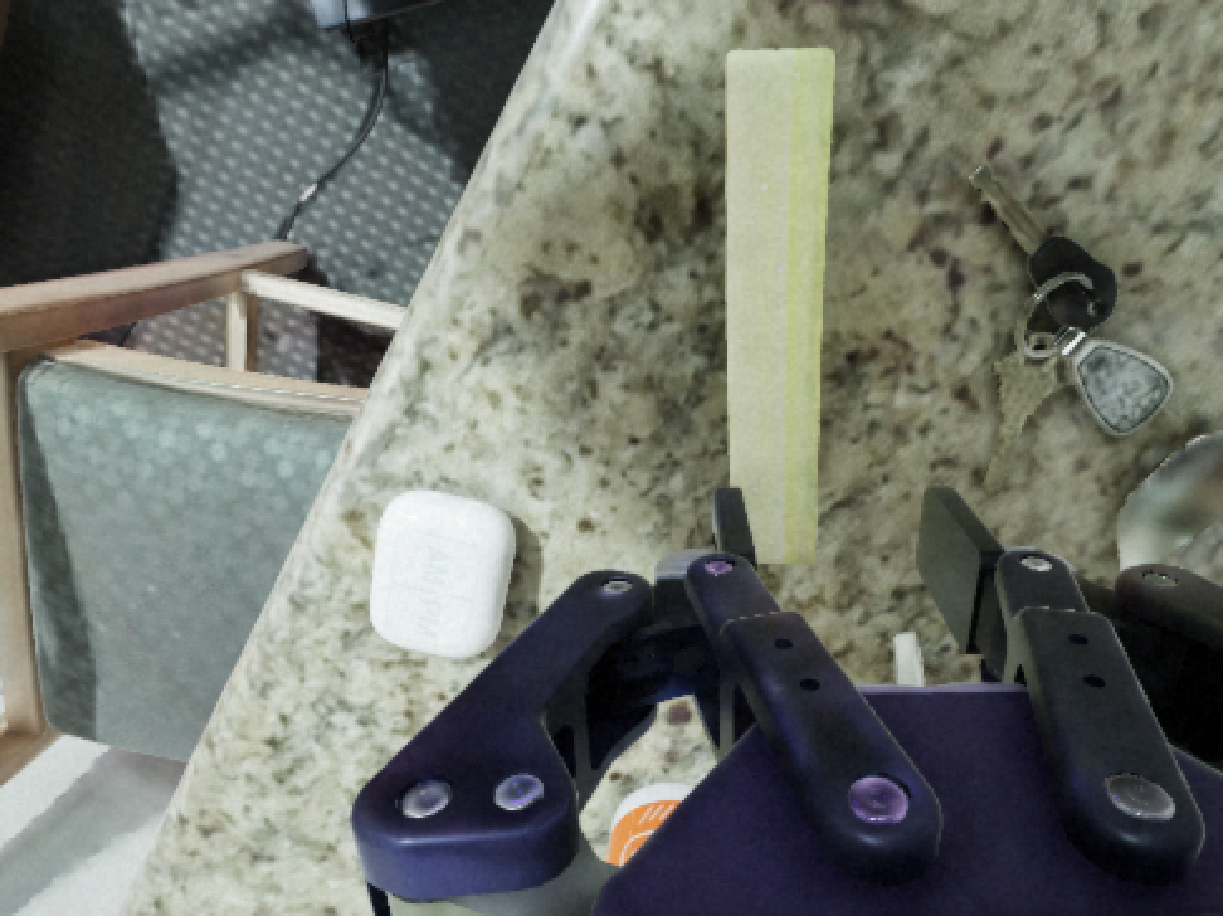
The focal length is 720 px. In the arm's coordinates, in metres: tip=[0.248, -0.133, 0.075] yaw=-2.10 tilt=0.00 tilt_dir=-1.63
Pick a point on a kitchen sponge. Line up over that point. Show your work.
Kitchen sponge: pixel (786, 101)
Spot straight below the gripper: (813, 492)
Gap right in the picture: about -0.011 m
Gap up in the picture: about 0.091 m
Picture right, in the arm's axes = (cos(yaw), sin(yaw)) = (cos(-2.10), sin(-2.10)) = (-0.505, -0.863)
Picture up, in the arm's axes = (-sin(yaw), cos(yaw)) = (0.863, -0.505)
Move = gap right * picture right + gap up * picture up = -0.011 * (-0.505, -0.863) + 0.091 * (0.863, -0.505) = (0.084, -0.036) m
New position = tip + move = (0.248, -0.133) + (0.084, -0.036) = (0.332, -0.169) m
Length of the move = sqrt(0.084^2 + (-0.036)^2) = 0.091 m
Lined up before the move (within 0.02 m)? 0.091 >= 0.02, so no
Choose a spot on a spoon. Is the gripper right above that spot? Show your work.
Spoon: pixel (1178, 481)
Spot straight below the gripper: (813, 492)
Gap right in the picture: about 0.134 m
Gap up in the picture: about -0.019 m
Picture right, in the arm's axes = (cos(yaw), sin(yaw)) = (cos(-2.10), sin(-2.10)) = (-0.505, -0.863)
Picture up, in the arm's axes = (-sin(yaw), cos(yaw)) = (0.863, -0.505)
Move = gap right * picture right + gap up * picture up = 0.134 * (-0.505, -0.863) + (-0.019) * (0.863, -0.505) = (-0.084, -0.106) m
New position = tip + move = (0.248, -0.133) + (-0.084, -0.106) = (0.164, -0.239) m
Length of the move = sqrt((-0.084)^2 + (-0.106)^2) = 0.135 m
Lined up (within 0.02 m)? 0.135 >= 0.02, so no
